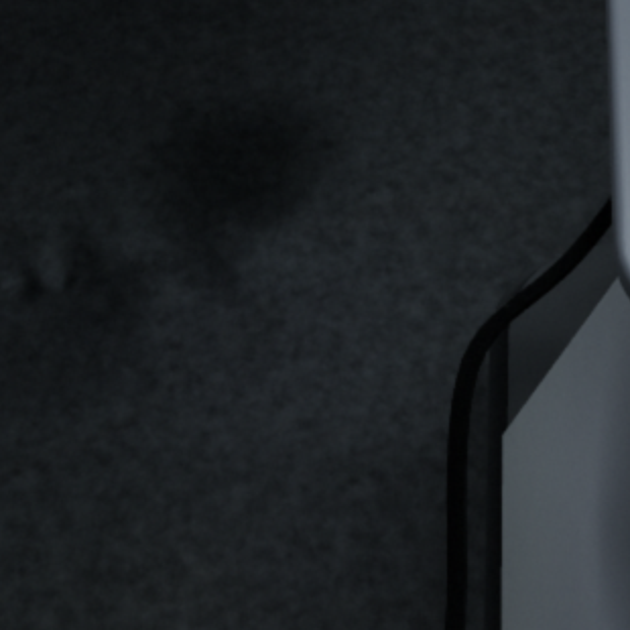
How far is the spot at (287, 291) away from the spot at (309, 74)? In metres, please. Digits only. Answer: 0.28
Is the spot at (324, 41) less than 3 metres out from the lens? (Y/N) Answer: Y.
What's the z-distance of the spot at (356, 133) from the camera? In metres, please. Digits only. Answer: 1.35
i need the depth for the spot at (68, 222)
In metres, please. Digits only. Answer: 1.34
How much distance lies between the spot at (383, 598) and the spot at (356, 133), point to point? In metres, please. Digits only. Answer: 0.53
